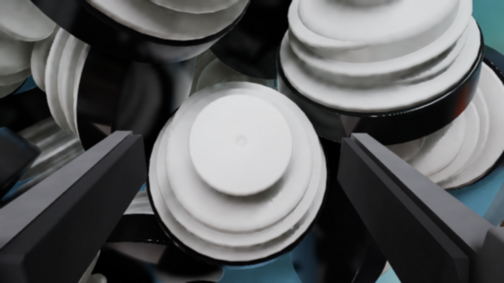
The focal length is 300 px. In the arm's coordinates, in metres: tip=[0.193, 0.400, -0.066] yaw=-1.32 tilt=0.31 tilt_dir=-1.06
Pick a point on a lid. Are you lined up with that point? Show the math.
Lid: pixel (222, 146)
Going straight down, the gripper lands at: (233, 147)
Error right in the picture ≈ -0.003 m
Error up in the picture ≈ 0.001 m
Picture right, in the arm's axes = (cos(yaw), sin(yaw)) = (cos(-1.32), sin(-1.32)) = (0.248, -0.969)
Picture up, in the arm's axes = (-sin(yaw), cos(yaw)) = (0.969, 0.248)
Move = error right × picture right + error up × picture up = -0.003 × (0.248, -0.969) + 0.001 × (0.969, 0.248) = (0.000, 0.003) m
New position = tip + move = (0.193, 0.400) + (0.000, 0.003) = (0.193, 0.403) m
Length of the move = √(0.000² + 0.003²) = 0.003 m
Lined up (within 0.02 m)? 0.003 < 0.02, so yes
